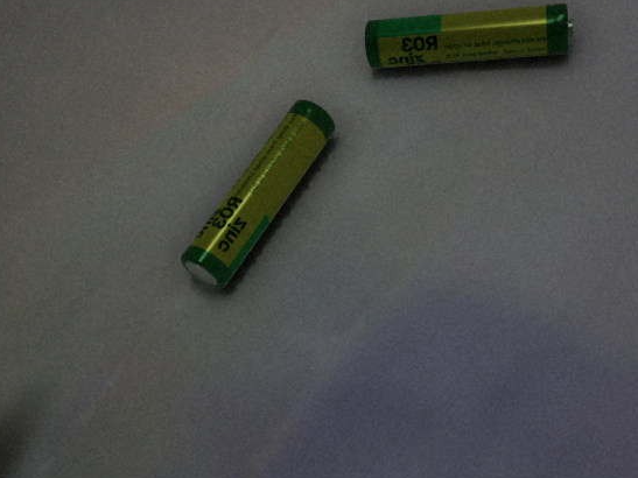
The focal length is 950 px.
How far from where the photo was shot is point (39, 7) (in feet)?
0.831

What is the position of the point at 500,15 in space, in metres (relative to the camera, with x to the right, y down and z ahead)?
(0.038, -0.046, 0.197)

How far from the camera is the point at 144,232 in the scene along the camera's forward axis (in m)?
0.201

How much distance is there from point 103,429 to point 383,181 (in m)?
0.073

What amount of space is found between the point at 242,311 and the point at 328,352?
0.020 meters

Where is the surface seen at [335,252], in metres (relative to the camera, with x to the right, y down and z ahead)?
(0.003, 0.003, 0.186)

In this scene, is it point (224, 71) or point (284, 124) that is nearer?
point (284, 124)

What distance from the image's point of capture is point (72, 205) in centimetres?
21.1

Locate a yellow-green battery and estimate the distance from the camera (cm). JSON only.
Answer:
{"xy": [432, 43], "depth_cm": 20.0}

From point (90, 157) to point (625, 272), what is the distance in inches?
4.72

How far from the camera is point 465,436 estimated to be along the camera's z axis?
0.520ft

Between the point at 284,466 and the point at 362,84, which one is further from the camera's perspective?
the point at 362,84

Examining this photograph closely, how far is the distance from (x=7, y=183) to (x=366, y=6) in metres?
0.092

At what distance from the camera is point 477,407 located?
0.528 feet

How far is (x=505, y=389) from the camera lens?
0.161m

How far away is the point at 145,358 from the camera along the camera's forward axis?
183 mm

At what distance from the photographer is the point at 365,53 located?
0.705ft

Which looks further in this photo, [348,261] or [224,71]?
[224,71]
